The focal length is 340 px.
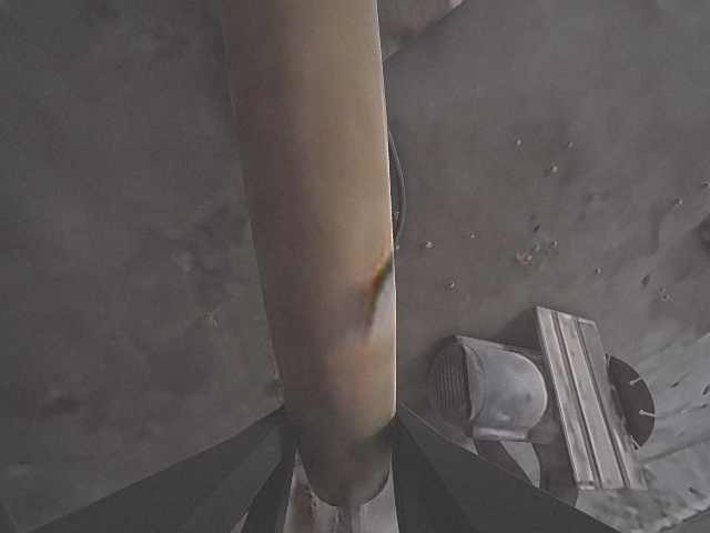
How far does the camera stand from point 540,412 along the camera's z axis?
0.316m

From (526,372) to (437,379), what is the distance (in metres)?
0.084

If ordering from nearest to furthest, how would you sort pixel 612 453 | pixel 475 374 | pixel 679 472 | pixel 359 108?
pixel 359 108
pixel 475 374
pixel 612 453
pixel 679 472

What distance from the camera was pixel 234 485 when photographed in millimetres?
55

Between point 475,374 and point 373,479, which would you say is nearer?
point 373,479

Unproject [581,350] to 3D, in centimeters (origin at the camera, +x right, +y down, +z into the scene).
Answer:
(24.5, 9.1, 36.5)

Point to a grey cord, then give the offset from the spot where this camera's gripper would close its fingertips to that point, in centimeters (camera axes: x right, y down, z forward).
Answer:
[395, 161], offset (3.3, -12.3, 13.8)

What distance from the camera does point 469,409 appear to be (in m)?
0.297

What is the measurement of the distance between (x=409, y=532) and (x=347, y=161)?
8.4 centimetres

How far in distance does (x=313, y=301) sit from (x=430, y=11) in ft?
0.667

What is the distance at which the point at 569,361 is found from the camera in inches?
13.76

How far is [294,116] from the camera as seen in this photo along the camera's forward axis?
0.060 metres

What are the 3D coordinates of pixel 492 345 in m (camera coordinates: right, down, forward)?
(0.147, 0.085, 0.362)

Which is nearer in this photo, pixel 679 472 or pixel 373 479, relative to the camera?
pixel 373 479

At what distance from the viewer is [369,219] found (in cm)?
6.9

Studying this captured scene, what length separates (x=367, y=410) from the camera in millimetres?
79

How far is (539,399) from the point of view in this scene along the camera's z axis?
1.037 feet

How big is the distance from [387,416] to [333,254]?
0.045 metres
